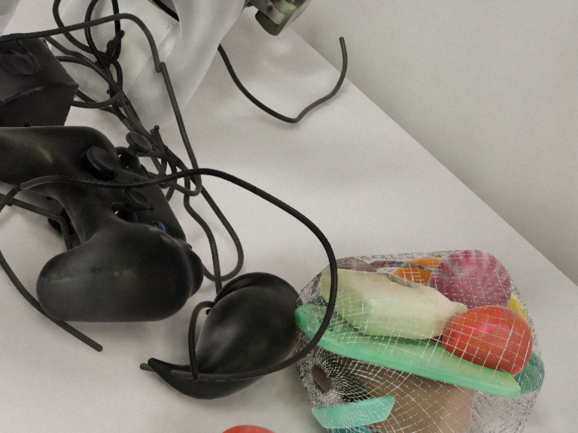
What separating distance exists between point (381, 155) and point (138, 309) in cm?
46.7

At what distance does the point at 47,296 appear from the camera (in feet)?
3.94

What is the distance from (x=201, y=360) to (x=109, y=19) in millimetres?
251

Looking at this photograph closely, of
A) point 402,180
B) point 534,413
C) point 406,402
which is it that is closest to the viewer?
point 406,402

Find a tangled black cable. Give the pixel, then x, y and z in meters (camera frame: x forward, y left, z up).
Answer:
(4, 40), at (1.324, 0.169, 0.105)

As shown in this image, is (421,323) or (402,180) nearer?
(421,323)

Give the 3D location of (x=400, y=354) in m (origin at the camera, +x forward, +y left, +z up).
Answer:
(1.259, -0.063, -0.078)

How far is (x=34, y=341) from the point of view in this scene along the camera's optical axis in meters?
1.19

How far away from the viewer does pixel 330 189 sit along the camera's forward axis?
61.49 inches

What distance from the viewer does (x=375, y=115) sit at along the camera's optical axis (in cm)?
171.8

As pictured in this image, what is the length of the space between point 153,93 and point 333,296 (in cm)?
28.8

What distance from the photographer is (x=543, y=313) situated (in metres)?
1.60

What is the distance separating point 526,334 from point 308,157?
0.33 meters

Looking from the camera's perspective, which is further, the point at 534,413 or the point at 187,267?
the point at 534,413

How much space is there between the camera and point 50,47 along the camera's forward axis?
4.894 ft

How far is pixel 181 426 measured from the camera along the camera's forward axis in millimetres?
1206

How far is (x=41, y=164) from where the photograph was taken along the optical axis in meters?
1.28

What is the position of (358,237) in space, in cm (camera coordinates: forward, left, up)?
(152.5, -4.8, -1.4)
